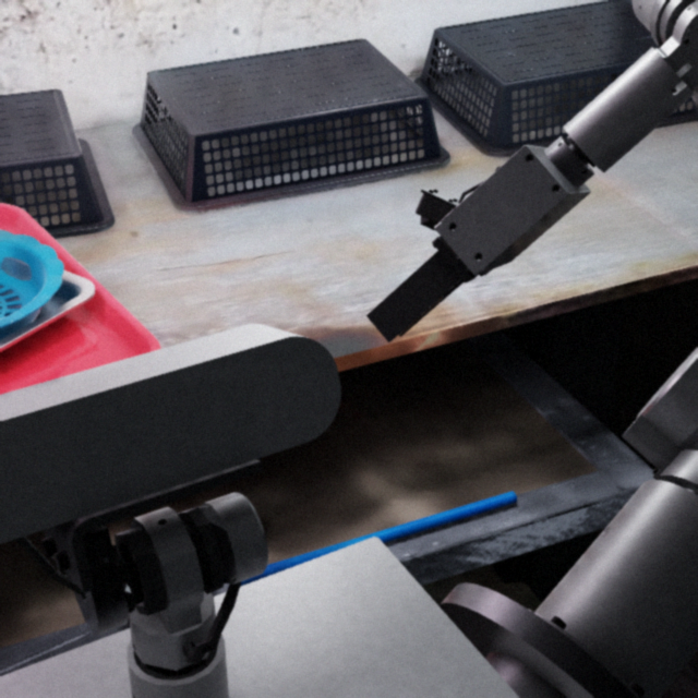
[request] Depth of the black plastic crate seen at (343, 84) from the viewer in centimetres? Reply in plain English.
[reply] The range from the camera to the black plastic crate seen at (343, 84) is 178.1 cm.
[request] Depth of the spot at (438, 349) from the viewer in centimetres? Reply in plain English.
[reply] The range from the camera to the spot at (438, 349) is 177.4 cm.
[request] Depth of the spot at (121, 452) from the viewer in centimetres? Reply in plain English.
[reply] The range from the camera to the spot at (121, 452) is 46.4 cm.
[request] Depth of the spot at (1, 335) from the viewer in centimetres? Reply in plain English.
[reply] The range from the camera to the spot at (1, 335) is 123.6 cm.
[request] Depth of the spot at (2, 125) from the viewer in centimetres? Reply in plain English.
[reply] The range from the camera to the spot at (2, 125) is 167.9 cm.
